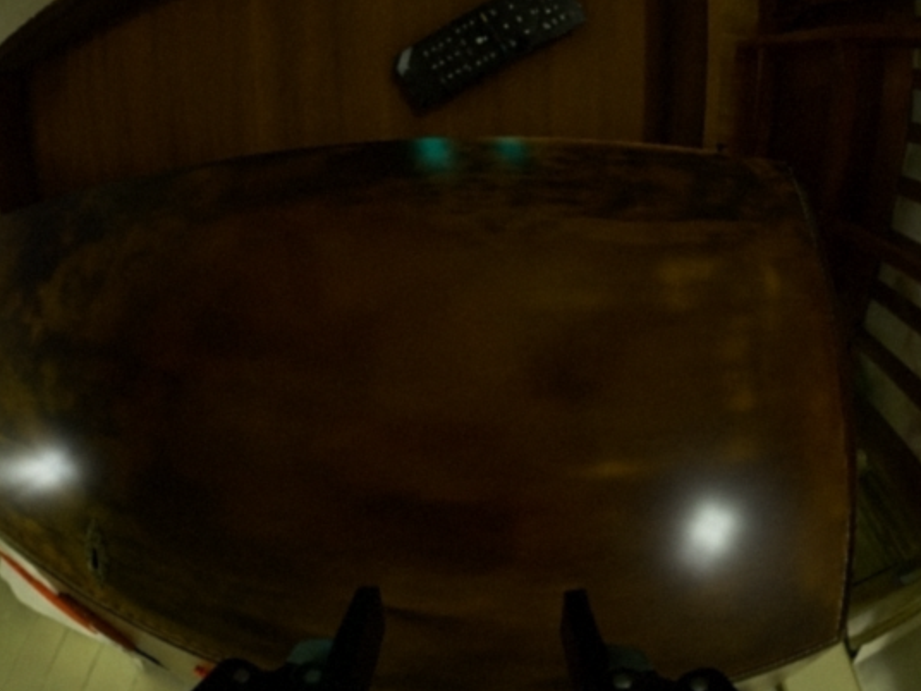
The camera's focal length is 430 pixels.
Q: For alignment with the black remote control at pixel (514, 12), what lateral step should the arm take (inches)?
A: 1.1 in right
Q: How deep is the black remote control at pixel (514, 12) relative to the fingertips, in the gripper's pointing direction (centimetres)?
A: 19.3 cm
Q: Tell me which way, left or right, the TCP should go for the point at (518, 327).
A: Right
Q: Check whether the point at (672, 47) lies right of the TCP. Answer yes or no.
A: Yes
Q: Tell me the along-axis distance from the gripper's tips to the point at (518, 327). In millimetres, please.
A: 101 mm
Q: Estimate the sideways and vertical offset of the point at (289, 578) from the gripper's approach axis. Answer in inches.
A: 3.8 in left, 1.8 in down
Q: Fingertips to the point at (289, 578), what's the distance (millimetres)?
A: 119 mm
